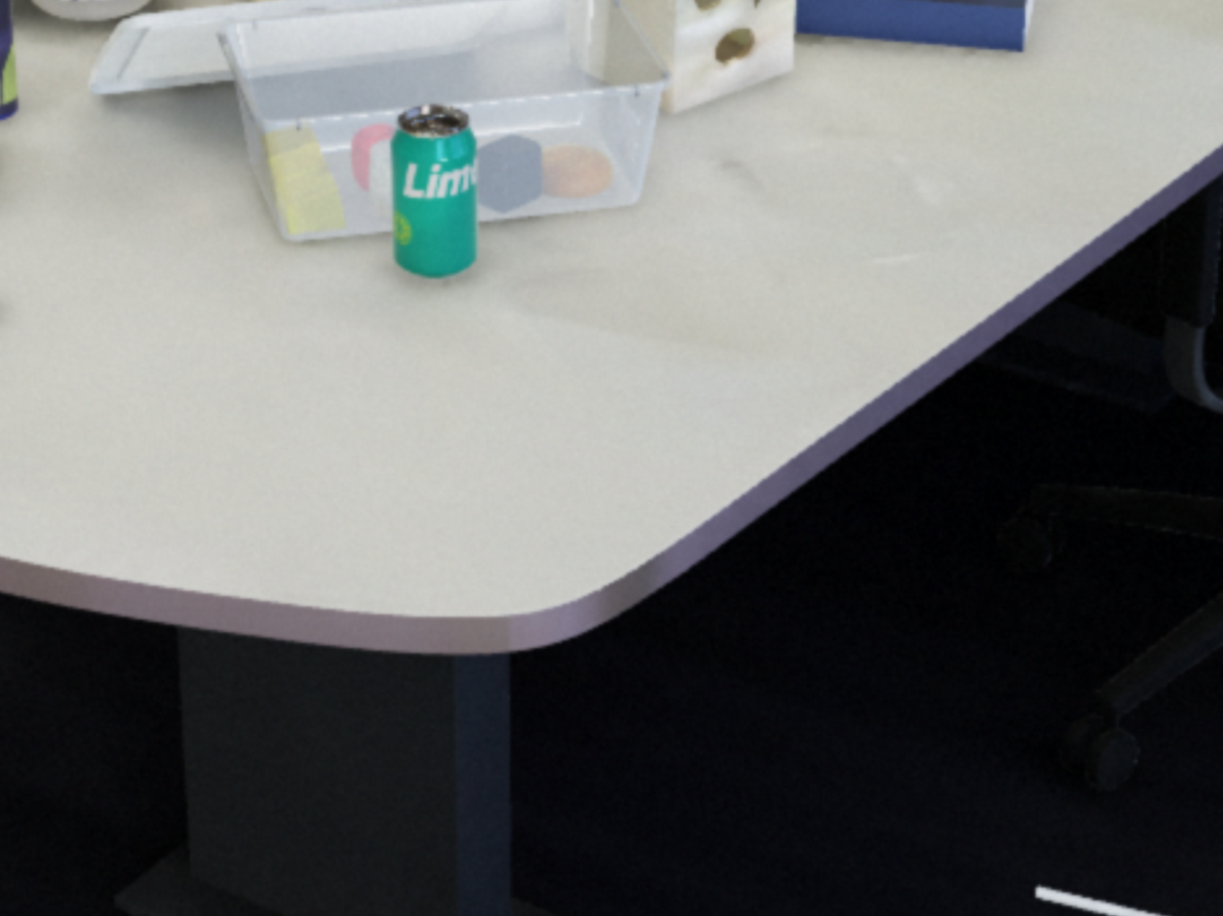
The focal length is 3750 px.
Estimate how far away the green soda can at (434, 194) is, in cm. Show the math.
Real size ≈ 13.2 cm
Edge pixels: (434, 104), (434, 280)
Size in pixels = 280 - 104 = 176 px
Depth = focal length · real size / size in pixels = 3750 · 13.2 / 176 = 281.2 cm
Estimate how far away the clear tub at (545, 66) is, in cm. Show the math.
Real size ≈ 32.7 cm
Edge pixels: (244, 133), (671, 87)
Size in pixels = √((671 - 244)² + (133 - 87)²) = 429 px
Depth = focal length · real size / size in pixels = 3750 · 32.7 / 429 = 285.8 cm
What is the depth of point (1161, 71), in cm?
318.3
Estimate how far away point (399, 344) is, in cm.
273.3
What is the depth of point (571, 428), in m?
2.629
